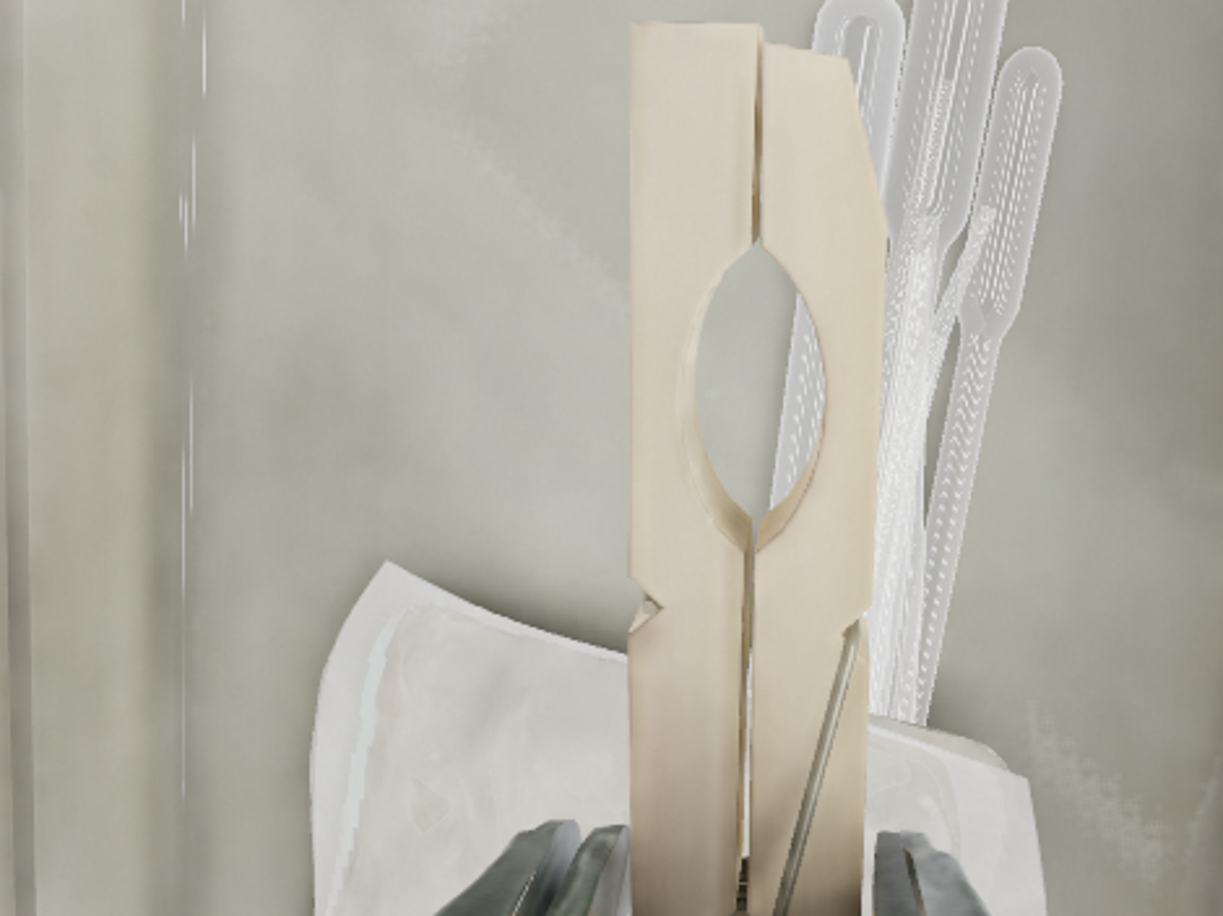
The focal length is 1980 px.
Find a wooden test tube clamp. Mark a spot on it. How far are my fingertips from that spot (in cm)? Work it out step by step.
Where the fingertips would meet: at (750, 762), depth ~ 13.9 cm
Wooden test tube clamp: at (807, 126), depth ~ 12.3 cm
Ahead = object depth - fingertip depth = 12.3 - 13.9 = -1.6 cm
Right of the fingertips ~ 0.3 cm
Down from the fingertips ~ -4.0 cm
Straight-line distance = sqrt(ahead**2 + right**2 + down**2) = sqrt((-1.6)**2 + 0.3**2 + (-4.0)**2) = 4.3 cm
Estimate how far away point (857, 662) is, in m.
0.132
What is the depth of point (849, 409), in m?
0.127
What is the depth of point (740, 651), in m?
0.132
